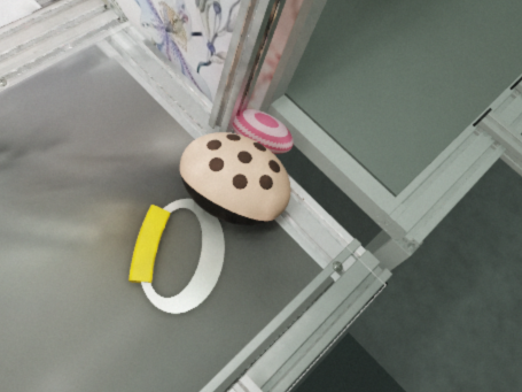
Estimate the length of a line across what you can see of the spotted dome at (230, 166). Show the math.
Real span: about 11.7 cm
Edges: (180, 164), (285, 169)
Apparent span = sqrt((285 - 180)^2 + (169 - 164)^2) = 105 px
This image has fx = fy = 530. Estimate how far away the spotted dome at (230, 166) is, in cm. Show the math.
Distance = focal length * real span / apparent span = 530 * 11.7 / 105 = 59.1 cm
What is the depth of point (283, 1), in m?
0.496
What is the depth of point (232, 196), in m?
0.559
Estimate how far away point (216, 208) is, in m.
0.568
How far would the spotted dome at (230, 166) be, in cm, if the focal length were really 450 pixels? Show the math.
Distance = focal length * real span / apparent span = 450 * 11.7 / 105 = 50.1 cm
